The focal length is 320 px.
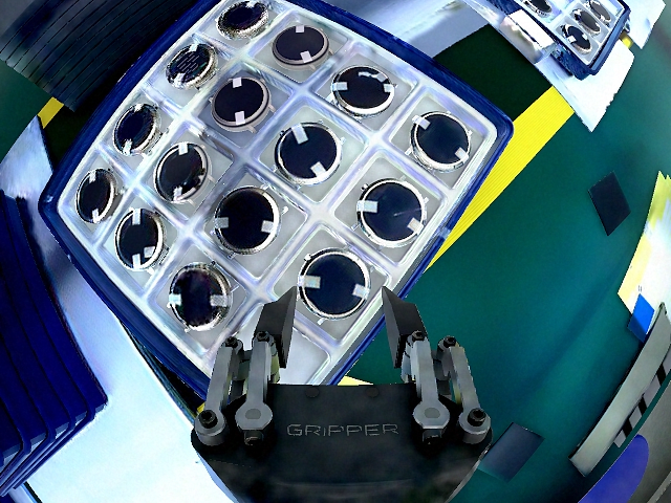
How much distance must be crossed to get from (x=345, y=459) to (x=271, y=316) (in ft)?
0.267

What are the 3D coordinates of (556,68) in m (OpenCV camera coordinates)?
(0.255, -0.211, 0.269)

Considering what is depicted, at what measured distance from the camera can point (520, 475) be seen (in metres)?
0.232

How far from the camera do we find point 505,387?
0.241m

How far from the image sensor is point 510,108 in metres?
0.265

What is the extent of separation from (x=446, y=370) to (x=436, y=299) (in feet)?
0.467

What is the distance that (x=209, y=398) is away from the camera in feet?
0.287

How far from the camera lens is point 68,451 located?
22.2cm

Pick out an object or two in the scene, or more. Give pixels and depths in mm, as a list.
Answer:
- pale blue sheet (577, 93): 267 mm
- grey flat bar (655, 335): 235 mm

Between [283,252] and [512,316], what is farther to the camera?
[512,316]

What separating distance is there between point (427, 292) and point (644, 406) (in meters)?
0.345

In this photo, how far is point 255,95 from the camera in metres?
0.205

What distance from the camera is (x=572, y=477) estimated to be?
229 mm

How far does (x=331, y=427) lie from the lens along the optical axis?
8.7cm

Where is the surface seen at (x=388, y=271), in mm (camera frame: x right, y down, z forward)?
(33, 13, 198)

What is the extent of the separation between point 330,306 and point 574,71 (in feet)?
1.245

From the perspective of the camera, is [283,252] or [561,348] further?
[561,348]

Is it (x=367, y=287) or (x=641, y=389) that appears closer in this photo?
(x=367, y=287)
